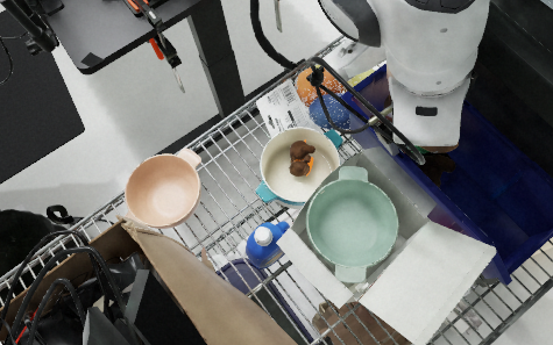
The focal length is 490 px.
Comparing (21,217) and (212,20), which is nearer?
(212,20)

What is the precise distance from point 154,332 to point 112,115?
4.457ft

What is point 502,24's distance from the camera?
55.3 centimetres

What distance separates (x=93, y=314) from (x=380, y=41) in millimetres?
394

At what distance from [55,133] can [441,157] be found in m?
1.400

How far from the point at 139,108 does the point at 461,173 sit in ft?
4.045

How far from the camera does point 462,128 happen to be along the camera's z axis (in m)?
0.728

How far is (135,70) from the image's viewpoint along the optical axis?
1.774 meters

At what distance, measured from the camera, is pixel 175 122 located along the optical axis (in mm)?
1690

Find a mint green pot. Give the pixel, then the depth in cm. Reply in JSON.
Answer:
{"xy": [363, 235], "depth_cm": 67.8}

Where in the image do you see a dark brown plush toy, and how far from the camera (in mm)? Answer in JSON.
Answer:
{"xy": [300, 163], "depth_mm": 790}

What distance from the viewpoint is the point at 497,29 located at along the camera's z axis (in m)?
0.552

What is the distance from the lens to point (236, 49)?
178.1 cm

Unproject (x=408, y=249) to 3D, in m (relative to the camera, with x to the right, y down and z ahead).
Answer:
(0.166, 0.097, 0.629)

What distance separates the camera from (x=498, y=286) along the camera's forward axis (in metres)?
1.450

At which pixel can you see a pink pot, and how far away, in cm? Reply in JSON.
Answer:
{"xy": [165, 185], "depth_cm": 82.3}

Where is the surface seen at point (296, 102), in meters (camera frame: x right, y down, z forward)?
(0.034, -0.119, 0.831)

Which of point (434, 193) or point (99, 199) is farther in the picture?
point (99, 199)

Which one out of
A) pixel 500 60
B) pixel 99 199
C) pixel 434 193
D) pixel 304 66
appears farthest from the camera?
pixel 99 199

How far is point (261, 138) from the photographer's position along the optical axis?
65.01 inches
